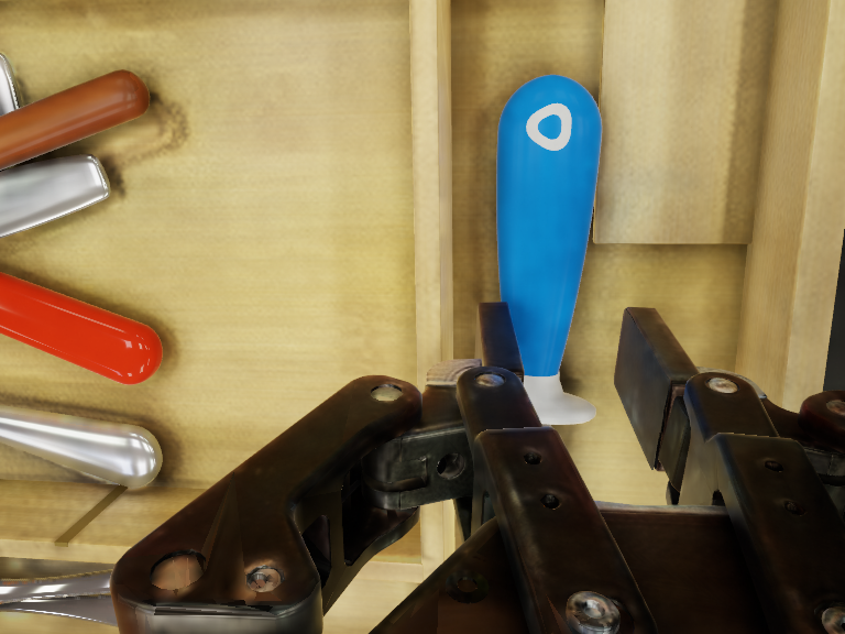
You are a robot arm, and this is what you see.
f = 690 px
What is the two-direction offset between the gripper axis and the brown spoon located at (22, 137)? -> Aligning the claw with the brown spoon located at (22, 137) in the end effector's frame takes 13.7 cm to the left and 4.5 cm up.
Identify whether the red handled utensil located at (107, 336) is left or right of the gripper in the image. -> Confirmed: left.
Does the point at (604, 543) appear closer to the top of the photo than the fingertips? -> No.
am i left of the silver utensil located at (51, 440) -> no
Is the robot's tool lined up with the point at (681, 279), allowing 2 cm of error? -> no
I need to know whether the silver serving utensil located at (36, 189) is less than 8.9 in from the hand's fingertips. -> yes
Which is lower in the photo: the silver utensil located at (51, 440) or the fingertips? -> In the photo, the silver utensil located at (51, 440) appears lower than the fingertips.
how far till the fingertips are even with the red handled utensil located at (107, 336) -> About 1.6 cm, forward only.
